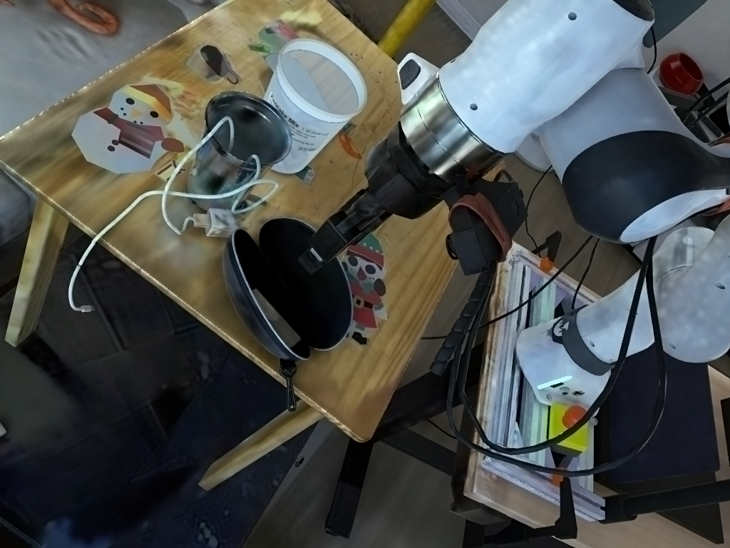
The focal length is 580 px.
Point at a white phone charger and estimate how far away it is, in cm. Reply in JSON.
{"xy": [215, 222], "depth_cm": 65.0}
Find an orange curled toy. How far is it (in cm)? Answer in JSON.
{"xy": [94, 27], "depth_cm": 132.5}
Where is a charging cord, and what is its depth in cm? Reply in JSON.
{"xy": [247, 185], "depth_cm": 56.8}
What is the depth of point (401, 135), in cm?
48.3
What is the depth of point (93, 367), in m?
1.056
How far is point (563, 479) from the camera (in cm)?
104.5
